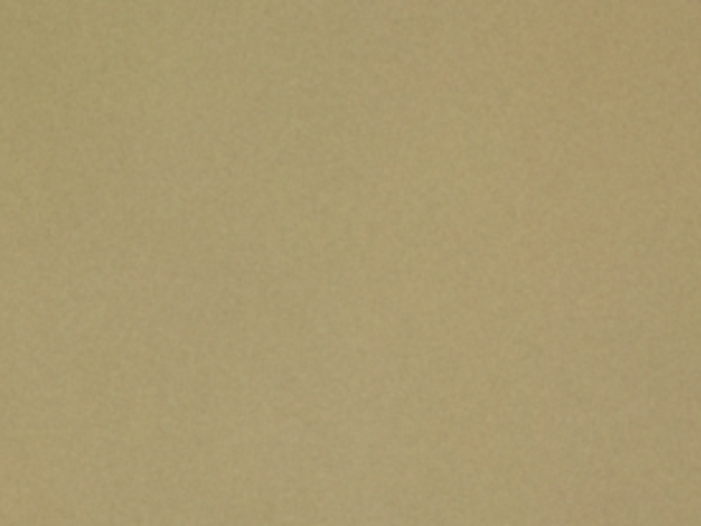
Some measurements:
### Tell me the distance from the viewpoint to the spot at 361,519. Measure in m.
0.027 m

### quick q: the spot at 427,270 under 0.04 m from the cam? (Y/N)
Y

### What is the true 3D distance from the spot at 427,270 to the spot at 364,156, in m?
0.002 m

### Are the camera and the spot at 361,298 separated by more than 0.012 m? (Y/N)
Y

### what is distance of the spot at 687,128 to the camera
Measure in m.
0.027 m

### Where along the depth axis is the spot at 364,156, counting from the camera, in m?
0.026 m

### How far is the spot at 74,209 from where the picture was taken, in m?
0.026 m

